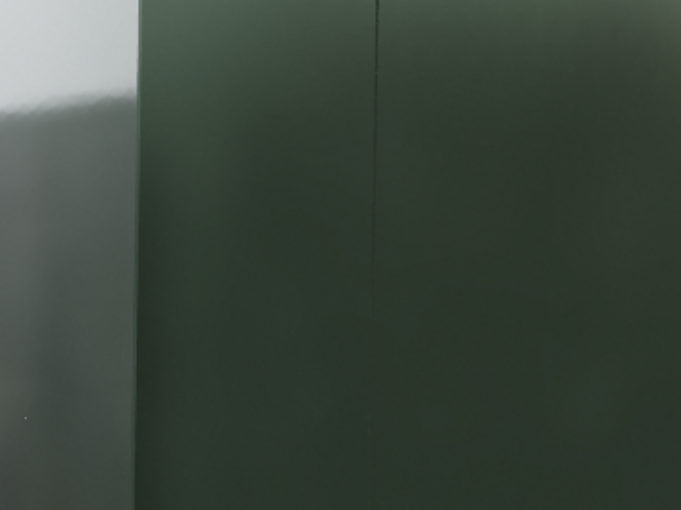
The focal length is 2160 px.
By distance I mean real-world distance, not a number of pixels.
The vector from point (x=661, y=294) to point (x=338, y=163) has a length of 54 cm.
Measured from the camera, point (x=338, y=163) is 258 cm away.
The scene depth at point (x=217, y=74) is 248 cm.
